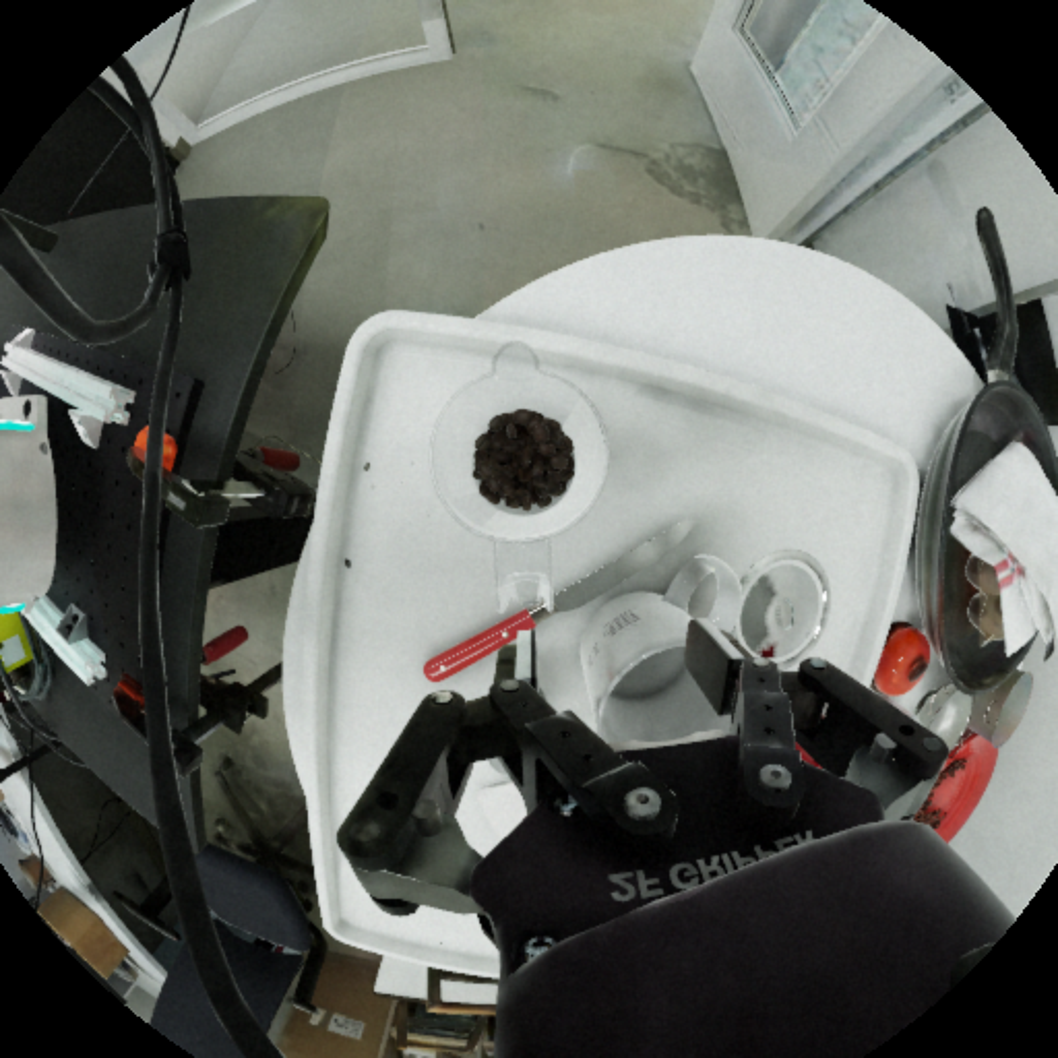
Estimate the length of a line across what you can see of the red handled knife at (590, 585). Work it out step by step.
Physical size ≈ 20.1 cm
Endpoints: (425, 675), (685, 534)
Size in the image = √((685 - 425)² + (675 - 534)²) = 296 px
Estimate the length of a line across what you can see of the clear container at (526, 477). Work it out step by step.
Physical size ≈ 8.1 cm
Endpoints: (452, 516), (607, 436)
Size in the image = √((607 - 452)² + (516 - 436)²) = 174 px
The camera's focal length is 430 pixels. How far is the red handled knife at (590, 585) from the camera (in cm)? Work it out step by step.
Distance = focal length × physical size / size in the image = 430 × 20.1 / 296 = 29.2 cm
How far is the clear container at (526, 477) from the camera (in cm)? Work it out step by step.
Distance = focal length × physical size / size in the image = 430 × 8.1 / 174 = 20.0 cm
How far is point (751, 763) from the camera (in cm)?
6.6
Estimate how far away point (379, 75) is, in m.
0.867
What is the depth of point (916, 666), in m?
0.249
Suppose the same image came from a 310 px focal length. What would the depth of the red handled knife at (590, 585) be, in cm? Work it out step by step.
Distance = focal length × physical size / size in the image = 310 × 20.1 / 296 = 21.1 cm
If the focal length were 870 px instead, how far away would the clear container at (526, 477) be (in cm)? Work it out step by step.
Distance = focal length × physical size / size in the image = 870 × 8.1 / 174 = 40.5 cm
